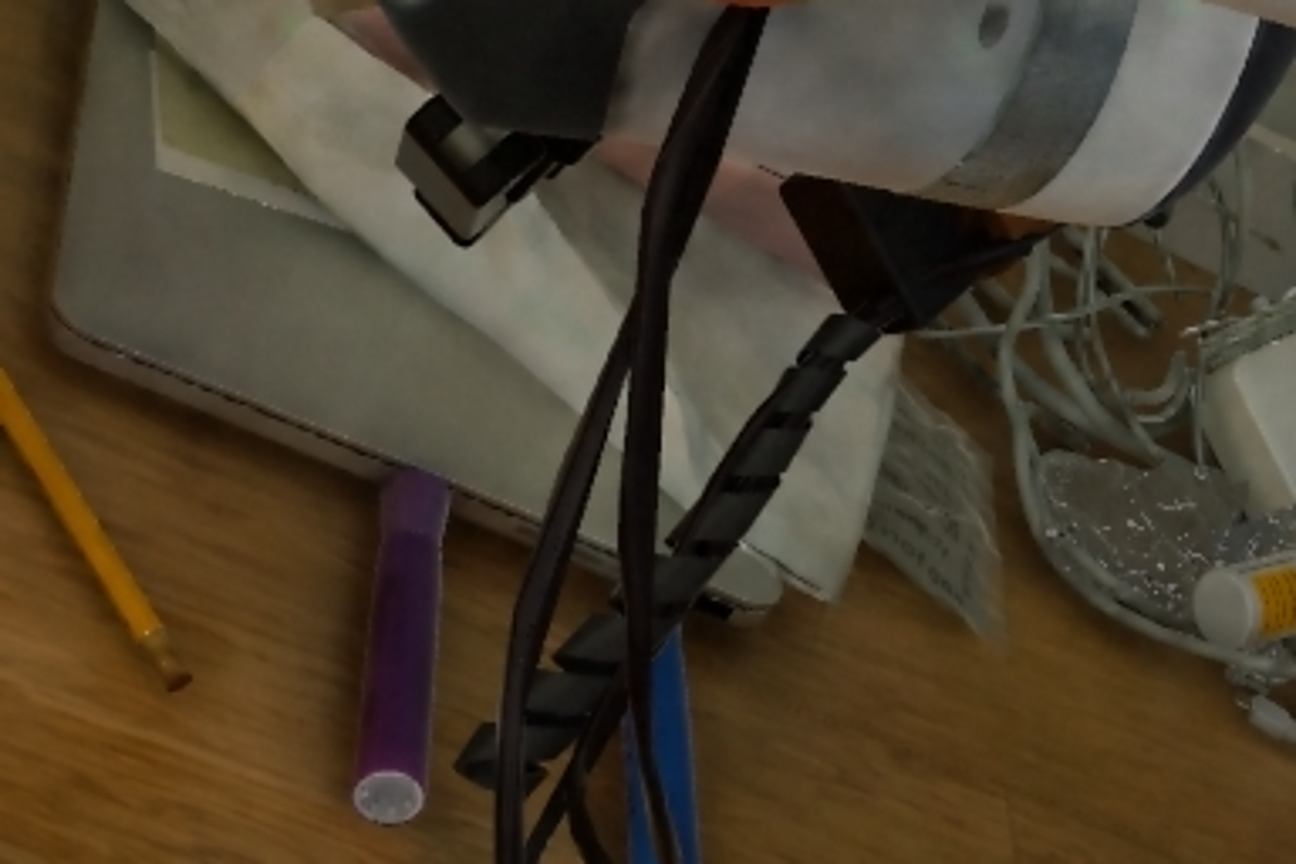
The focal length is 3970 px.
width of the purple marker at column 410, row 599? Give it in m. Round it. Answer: 0.02 metres
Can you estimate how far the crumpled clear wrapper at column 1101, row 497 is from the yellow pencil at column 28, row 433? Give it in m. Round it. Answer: 0.37 metres
